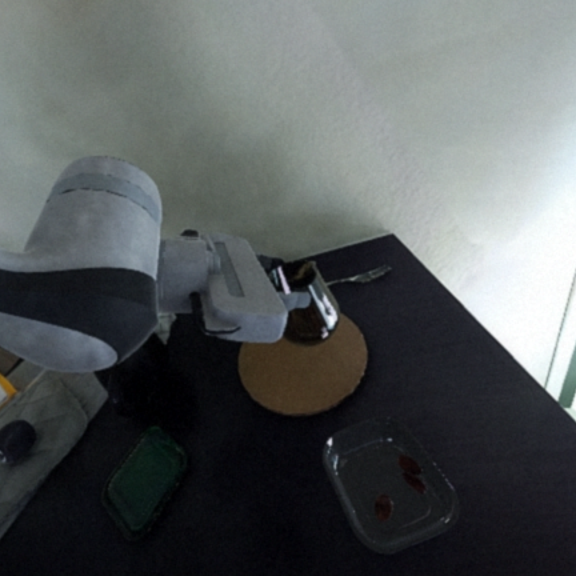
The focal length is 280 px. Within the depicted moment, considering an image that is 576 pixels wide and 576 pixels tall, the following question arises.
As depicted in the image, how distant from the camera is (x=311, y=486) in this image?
321 mm

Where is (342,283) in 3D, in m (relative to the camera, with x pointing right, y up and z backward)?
(0.081, 0.015, -0.540)

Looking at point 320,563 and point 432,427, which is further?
point 432,427

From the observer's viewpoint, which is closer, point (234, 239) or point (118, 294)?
point (118, 294)

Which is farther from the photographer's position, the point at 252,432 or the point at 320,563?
the point at 252,432

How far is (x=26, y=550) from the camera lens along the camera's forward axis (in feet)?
1.02

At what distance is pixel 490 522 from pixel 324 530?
0.423 ft

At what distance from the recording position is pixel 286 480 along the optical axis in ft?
1.07

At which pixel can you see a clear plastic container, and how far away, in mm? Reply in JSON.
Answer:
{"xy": [368, 462], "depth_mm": 328}

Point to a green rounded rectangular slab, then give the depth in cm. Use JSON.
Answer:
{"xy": [131, 502], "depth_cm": 32.7}

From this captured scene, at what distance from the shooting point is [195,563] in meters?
0.29

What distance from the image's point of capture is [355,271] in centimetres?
55.7

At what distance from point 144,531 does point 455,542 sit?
28.2 centimetres

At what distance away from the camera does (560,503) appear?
293 millimetres

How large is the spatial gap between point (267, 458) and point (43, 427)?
37.3 centimetres

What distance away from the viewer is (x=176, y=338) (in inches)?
20.62

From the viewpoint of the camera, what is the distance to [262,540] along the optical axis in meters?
0.29

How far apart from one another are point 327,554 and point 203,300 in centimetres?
23.8

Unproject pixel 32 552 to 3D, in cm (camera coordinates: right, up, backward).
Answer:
(-29.5, -29.7, -30.8)
